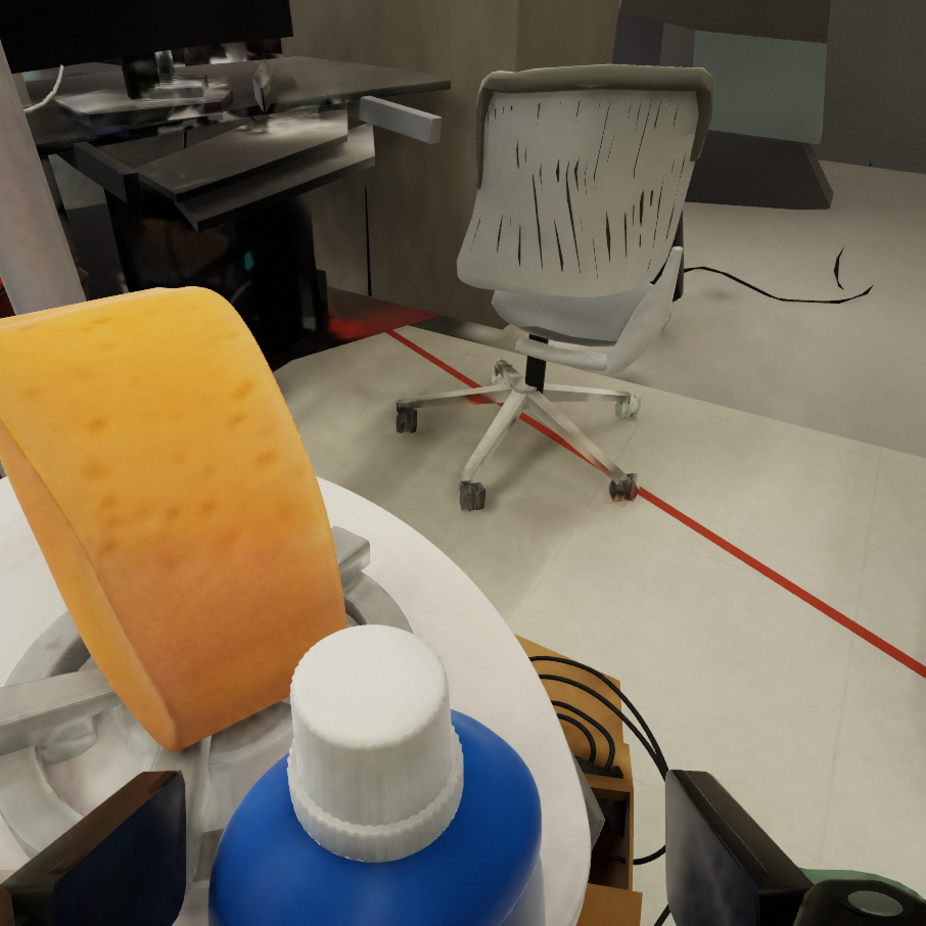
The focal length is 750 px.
**Question:** How much up or down, in tool terms, separates the jaws' aim from the orange wedge seen at (193, 564)?
A) 0.040 m down B) 0.040 m up
**Answer:** B

**Question:** lateral/vertical alignment correction for the spot at pixel (60, 294)
A) 0.140 m left and 0.130 m down B) 0.140 m left and 0.130 m up C) 0.140 m right and 0.130 m up D) 0.140 m right and 0.130 m down
**Answer:** B

**Question:** Which way is the orange wedge seen at (193, 564) from the fingertips, left or right, and how far?
A) 0.045 m right B) 0.045 m left
**Answer:** B

**Question:** For a straight-on approach to the spot at pixel (147, 476), what lateral and vertical repositioning does the gripper need first?
A) 0.052 m left and 0.057 m down B) 0.052 m right and 0.057 m down C) 0.052 m left and 0.057 m up D) 0.052 m right and 0.057 m up
**Answer:** C

**Question:** how far in front of the tool tip is the orange wedge seen at (193, 564), along the approach
A) 0.020 m B) 0.075 m C) 0.145 m D) 0.039 m
**Answer:** A

